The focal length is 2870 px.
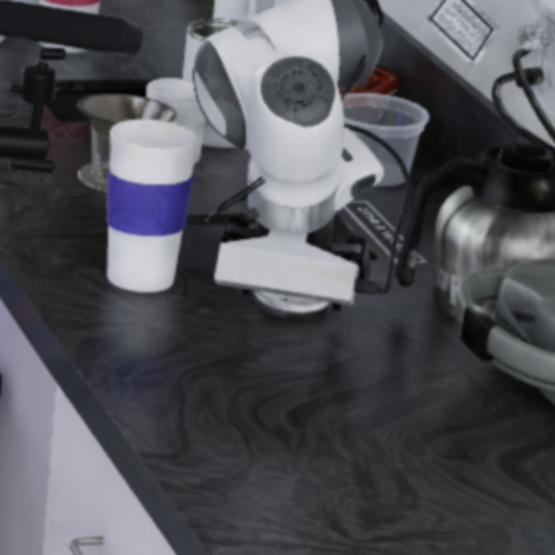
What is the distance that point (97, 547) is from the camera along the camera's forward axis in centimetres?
272.0

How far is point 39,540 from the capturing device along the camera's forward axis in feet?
9.531

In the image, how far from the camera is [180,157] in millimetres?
2857

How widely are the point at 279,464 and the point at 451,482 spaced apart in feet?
0.509

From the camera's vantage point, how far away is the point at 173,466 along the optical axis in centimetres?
255.3

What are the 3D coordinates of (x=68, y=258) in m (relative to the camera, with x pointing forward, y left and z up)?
(2.977, 0.216, 0.020)

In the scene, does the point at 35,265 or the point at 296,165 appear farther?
the point at 35,265

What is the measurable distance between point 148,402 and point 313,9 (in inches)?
15.86

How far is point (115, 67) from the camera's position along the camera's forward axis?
140.72 inches

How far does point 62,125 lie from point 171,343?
618 millimetres

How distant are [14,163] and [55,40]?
0.395 feet

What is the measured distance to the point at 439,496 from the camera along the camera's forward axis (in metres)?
2.555

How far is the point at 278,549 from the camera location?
7.963 ft

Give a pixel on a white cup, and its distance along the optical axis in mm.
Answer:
(162, 195), 2865 mm

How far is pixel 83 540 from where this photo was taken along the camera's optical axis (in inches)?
106.00

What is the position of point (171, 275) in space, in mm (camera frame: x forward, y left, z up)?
(2925, 107, 3)
